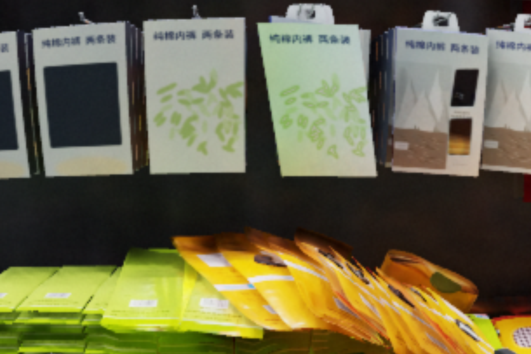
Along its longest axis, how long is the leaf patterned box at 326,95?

8.1 in

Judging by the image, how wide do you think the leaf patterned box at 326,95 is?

4.8 in

